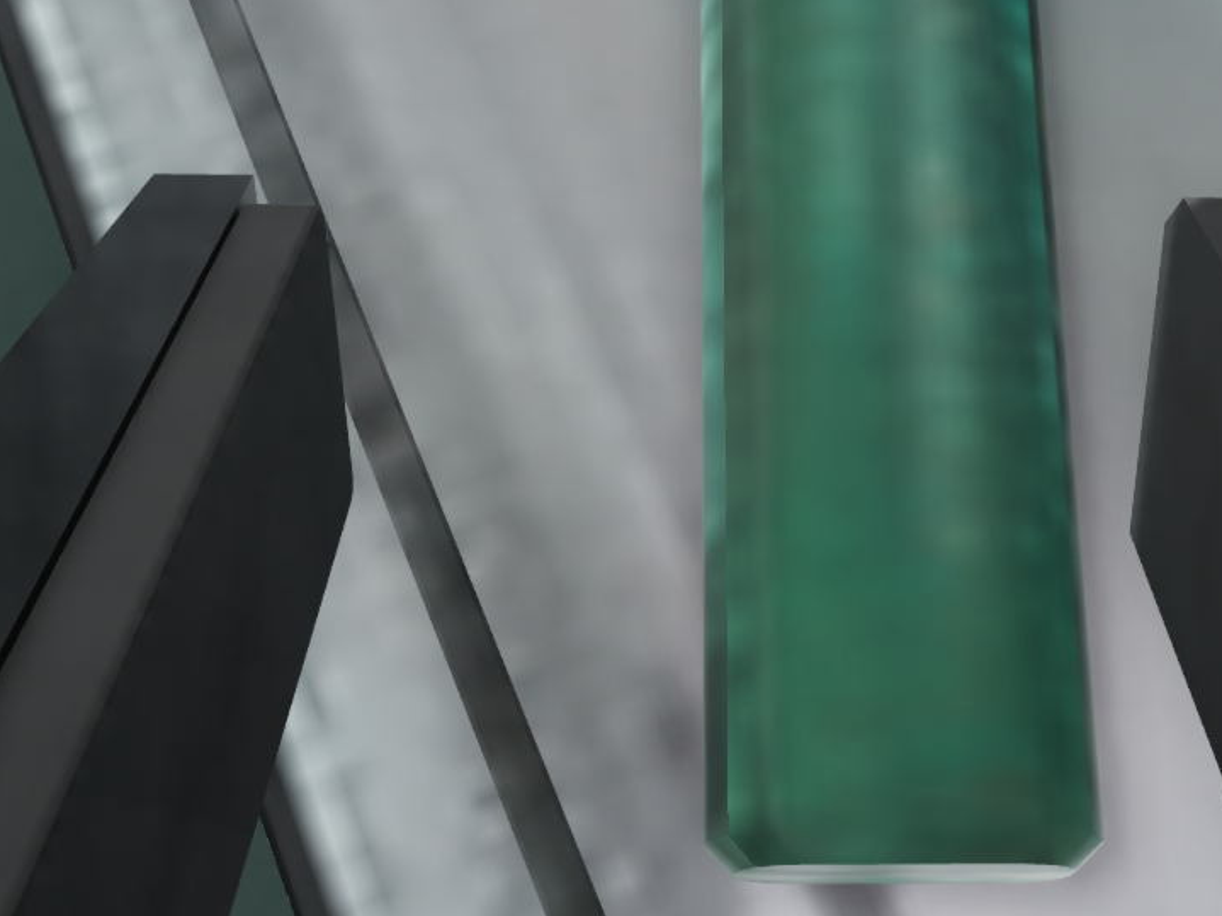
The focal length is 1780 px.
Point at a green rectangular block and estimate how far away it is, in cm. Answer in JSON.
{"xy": [835, 439], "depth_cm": 9.6}
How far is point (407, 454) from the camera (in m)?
0.107
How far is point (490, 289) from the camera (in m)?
0.111
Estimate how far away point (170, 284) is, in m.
0.064
